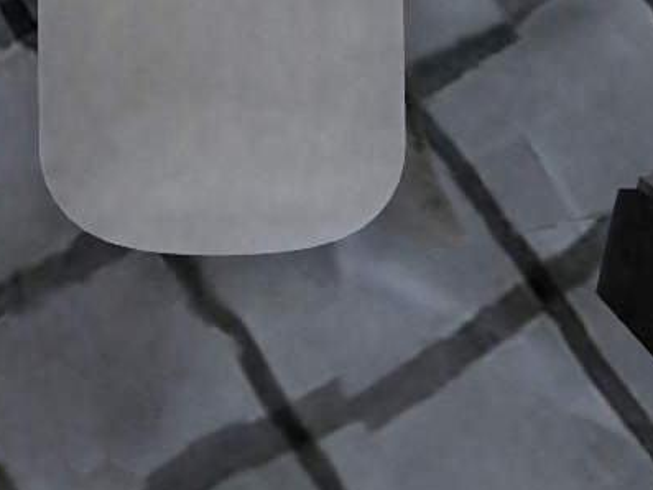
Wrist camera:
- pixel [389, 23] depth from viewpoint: 0.131 m
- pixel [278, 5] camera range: 0.116 m
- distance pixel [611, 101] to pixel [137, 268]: 0.114 m
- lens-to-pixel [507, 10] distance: 0.192 m
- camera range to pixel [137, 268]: 0.170 m
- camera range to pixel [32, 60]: 0.174 m
